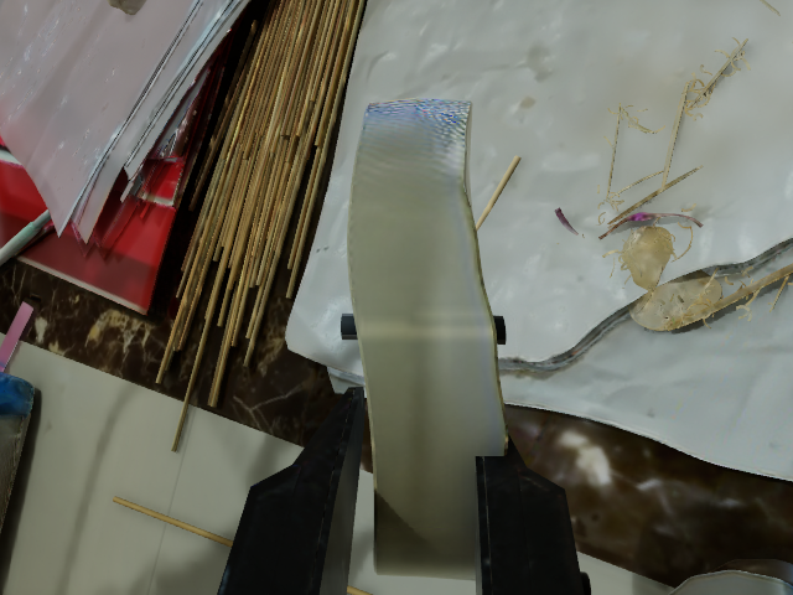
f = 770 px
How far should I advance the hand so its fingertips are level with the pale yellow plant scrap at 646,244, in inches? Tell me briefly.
Something like 7.3 in.

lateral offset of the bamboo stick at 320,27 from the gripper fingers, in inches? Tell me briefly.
2.8 in left or so.

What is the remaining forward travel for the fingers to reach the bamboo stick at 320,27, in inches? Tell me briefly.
Roughly 14.8 in ahead of the tips.

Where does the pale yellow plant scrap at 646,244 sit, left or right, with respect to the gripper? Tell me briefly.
Easy: right.

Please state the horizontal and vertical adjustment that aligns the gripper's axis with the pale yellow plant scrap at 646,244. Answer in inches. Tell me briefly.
Move the gripper 3.6 in right and 2.4 in down.

